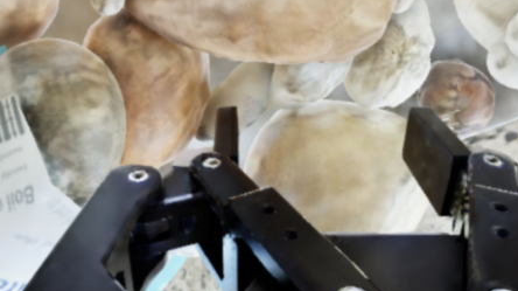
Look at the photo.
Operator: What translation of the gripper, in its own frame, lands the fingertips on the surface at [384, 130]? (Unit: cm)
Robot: 3.6 cm right, 1.9 cm down and 3.2 cm forward
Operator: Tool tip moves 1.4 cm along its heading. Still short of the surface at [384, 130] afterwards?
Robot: yep
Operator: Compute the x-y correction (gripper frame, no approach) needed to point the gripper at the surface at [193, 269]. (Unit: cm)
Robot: 6.4 cm left and 16.2 cm down
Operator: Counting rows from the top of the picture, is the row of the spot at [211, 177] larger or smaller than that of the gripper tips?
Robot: larger
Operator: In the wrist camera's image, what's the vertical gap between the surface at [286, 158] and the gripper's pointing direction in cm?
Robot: 2.9 cm down
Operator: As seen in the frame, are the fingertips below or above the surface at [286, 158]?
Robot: above
